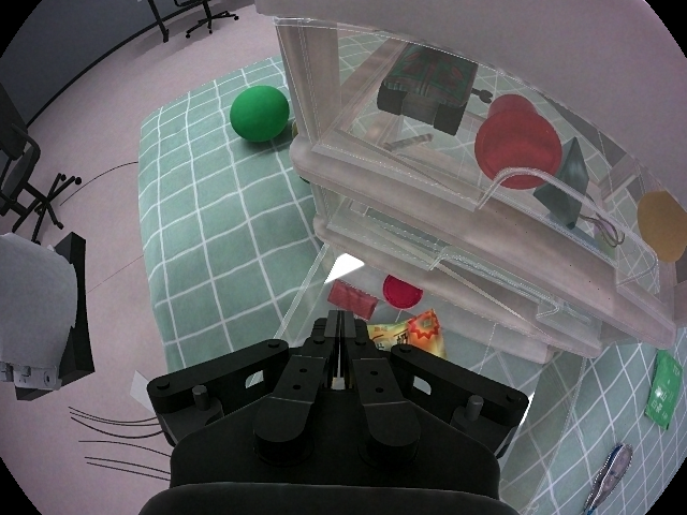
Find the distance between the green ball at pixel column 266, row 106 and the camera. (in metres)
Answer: 0.226
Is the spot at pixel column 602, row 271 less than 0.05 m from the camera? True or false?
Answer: False.
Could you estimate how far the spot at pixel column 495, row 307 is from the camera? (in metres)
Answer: 0.134
